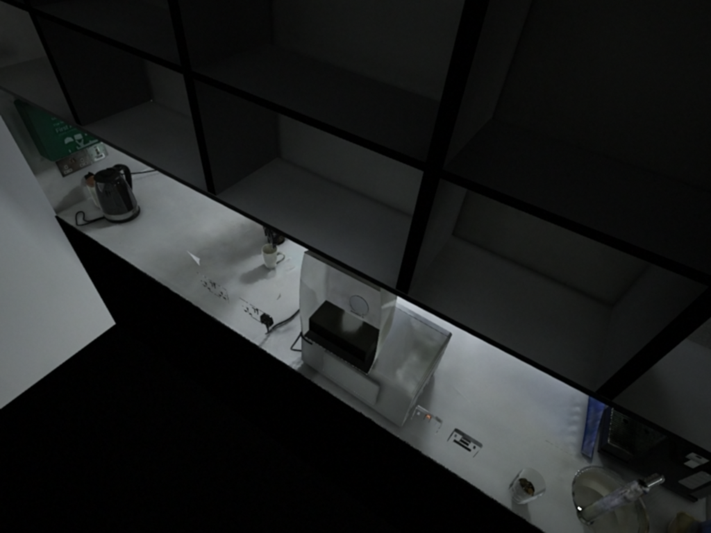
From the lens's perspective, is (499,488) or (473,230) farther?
(499,488)

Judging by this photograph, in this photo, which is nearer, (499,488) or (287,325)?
(499,488)

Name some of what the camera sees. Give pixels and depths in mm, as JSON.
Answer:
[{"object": "kettle", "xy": [109, 182], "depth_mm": 1861}, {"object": "translucent container", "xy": [541, 488], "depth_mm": 1229}]

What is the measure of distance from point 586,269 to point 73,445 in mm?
2490

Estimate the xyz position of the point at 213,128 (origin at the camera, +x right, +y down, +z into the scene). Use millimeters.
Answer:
(-353, -343, 1013)

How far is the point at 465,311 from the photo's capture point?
0.92 m

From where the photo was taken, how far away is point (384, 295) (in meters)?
1.02

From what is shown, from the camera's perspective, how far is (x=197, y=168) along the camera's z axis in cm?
121.6

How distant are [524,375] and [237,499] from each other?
1.50 meters

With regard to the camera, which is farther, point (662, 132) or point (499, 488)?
point (499, 488)

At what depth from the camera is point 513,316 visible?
0.92m

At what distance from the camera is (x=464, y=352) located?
5.434 ft

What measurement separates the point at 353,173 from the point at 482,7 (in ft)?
2.20

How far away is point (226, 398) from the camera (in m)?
2.26

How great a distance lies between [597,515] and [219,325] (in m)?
1.44

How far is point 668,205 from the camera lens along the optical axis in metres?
0.68

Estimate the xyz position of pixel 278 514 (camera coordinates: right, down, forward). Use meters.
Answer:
(-0.373, 1.206, 1.978)

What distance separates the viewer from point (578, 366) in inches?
33.25
